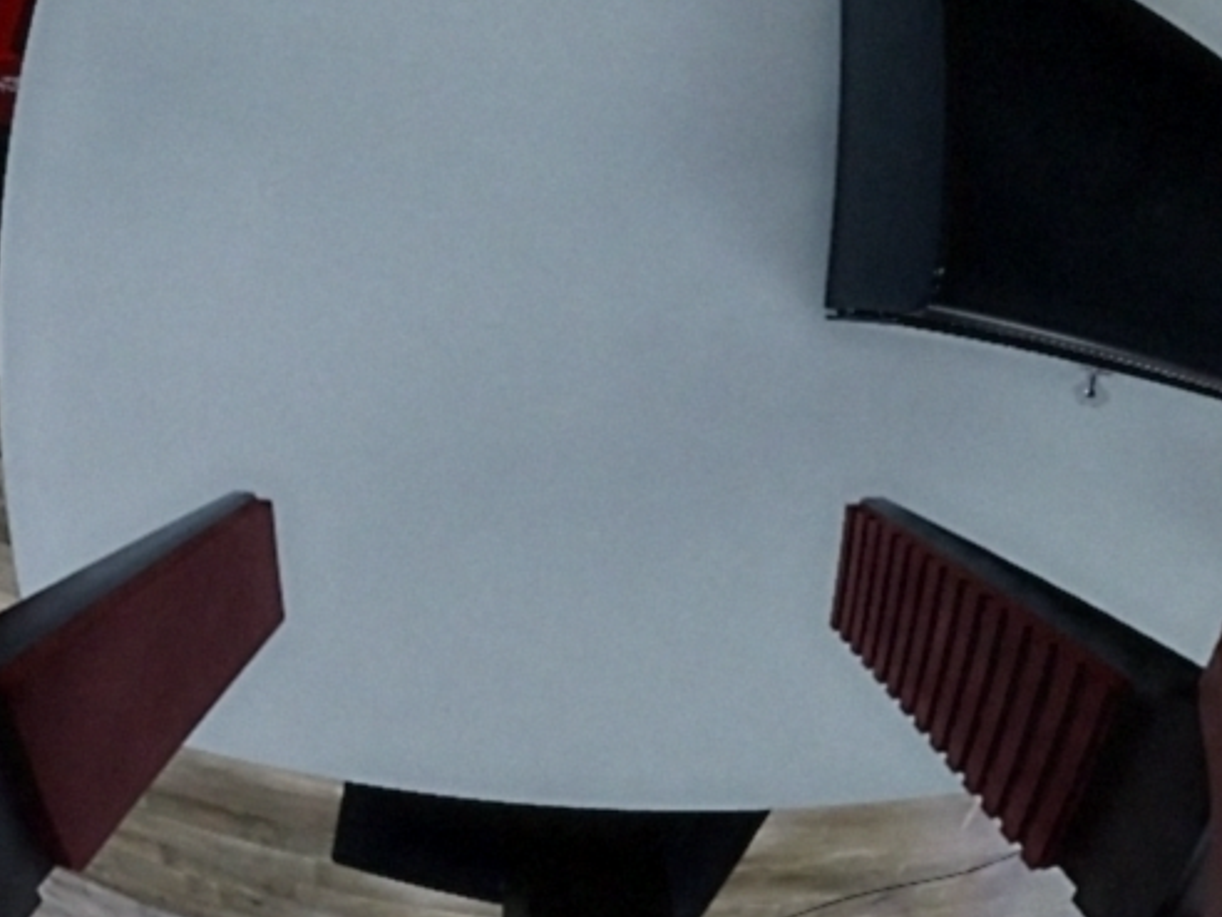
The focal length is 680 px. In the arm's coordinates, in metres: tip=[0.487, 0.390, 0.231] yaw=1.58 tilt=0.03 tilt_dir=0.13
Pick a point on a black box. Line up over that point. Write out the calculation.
Black box: at (1064, 103)
Where the gripper would land: (551, 396)
Error right in the picture ≈ 0.174 m
Error up in the picture ≈ 0.116 m
Picture right, in the arm's axes = (cos(yaw), sin(yaw)) = (cos(1.58), sin(1.58)) = (-0.009, 1.000)
Picture up, in the arm's axes = (-sin(yaw), cos(yaw)) = (-1.000, -0.009)
Move = error right × picture right + error up × picture up = 0.174 × (-0.009, 1.000) + 0.116 × (-1.000, -0.009) = (-0.118, 0.173) m
Target = tip + move = (0.487, 0.390) + (-0.118, 0.173) = (0.369, 0.563) m
Length of the move = √((-0.118)² + 0.173²) = 0.209 m
Lined up already (within 0.02 m)? 0.209 ≥ 0.02, so no
